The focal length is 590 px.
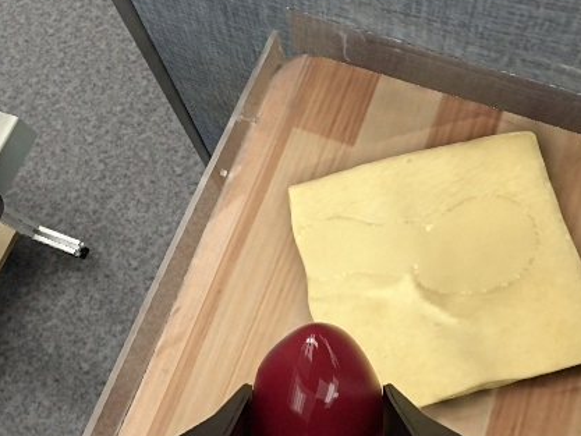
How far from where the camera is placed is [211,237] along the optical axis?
26.7 centimetres

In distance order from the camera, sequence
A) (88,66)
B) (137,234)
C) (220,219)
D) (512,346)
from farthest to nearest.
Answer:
(88,66)
(137,234)
(220,219)
(512,346)

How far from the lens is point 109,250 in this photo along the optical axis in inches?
35.45

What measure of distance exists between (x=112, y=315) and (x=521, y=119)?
2.391ft

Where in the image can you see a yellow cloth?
(463, 262)

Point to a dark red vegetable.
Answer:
[321, 396]

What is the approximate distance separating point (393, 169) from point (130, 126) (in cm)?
77.4

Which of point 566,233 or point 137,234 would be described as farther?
point 137,234

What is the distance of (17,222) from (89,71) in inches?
12.68

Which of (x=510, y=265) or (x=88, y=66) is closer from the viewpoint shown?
(x=510, y=265)

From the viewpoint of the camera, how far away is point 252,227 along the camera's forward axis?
0.267 m

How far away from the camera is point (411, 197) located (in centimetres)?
25.5

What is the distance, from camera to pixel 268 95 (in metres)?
0.286

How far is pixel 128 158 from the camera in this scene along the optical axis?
0.942 meters

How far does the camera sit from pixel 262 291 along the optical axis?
259 millimetres

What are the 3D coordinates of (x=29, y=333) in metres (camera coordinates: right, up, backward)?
(-0.380, -0.168, -0.872)

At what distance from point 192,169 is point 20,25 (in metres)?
0.423

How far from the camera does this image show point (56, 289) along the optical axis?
0.889m

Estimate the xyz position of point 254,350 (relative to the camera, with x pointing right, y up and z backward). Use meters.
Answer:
(-0.015, -0.056, -0.252)
